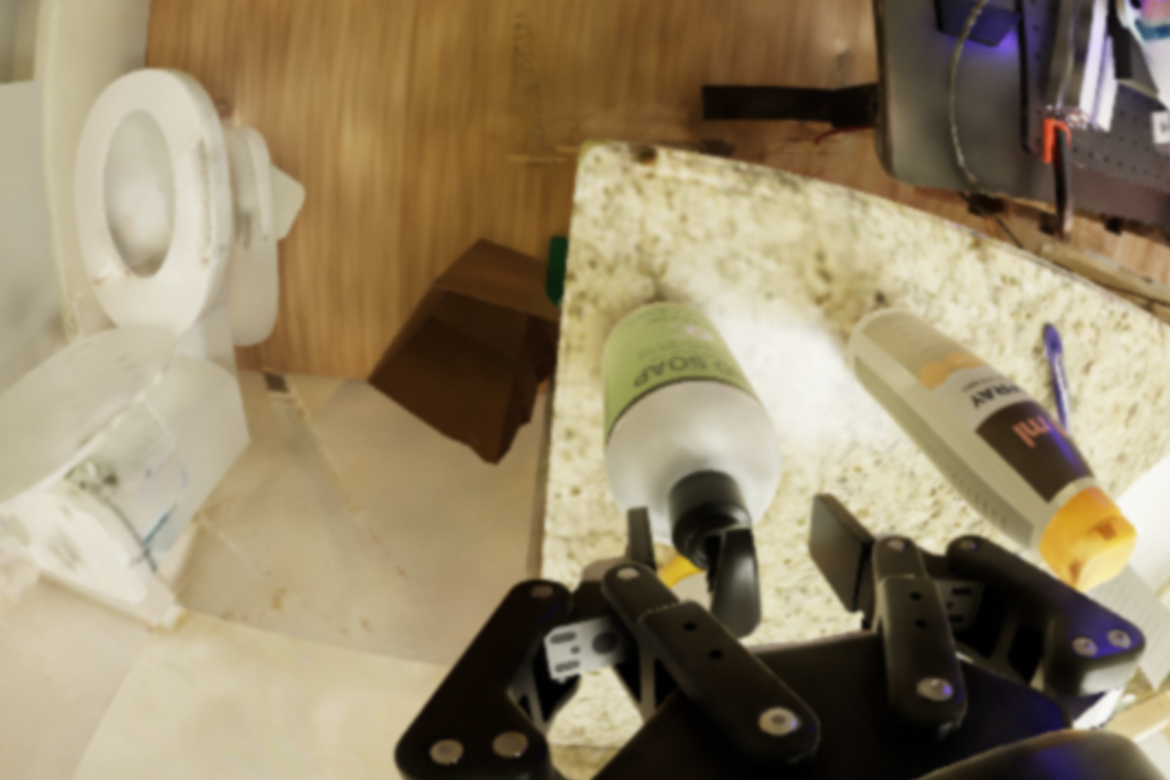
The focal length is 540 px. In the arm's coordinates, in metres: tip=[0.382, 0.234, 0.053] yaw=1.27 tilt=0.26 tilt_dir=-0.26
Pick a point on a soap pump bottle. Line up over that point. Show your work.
Soap pump bottle: at (659, 424)
Spot straight below the gripper: (721, 498)
Error right in the image ≈ -0.020 m
Error up in the image ≈ 0.024 m
Image right, in the arm's axes = (cos(yaw), sin(yaw)) = (cos(1.27), sin(1.27)) = (0.296, 0.955)
Image up, in the arm's axes = (-sin(yaw), cos(yaw)) = (-0.955, 0.296)
Move = error right * image right + error up * image up = -0.020 * (0.296, 0.955) + 0.024 * (-0.955, 0.296) = (-0.029, -0.012) m
Goal = tip + move = (0.382, 0.234) + (-0.029, -0.012) = (0.353, 0.222) m
Length of the move = sqrt((-0.029)^2 + (-0.012)^2) = 0.031 m
Already lined up (within 0.02 m)? 0.031 >= 0.02, so no
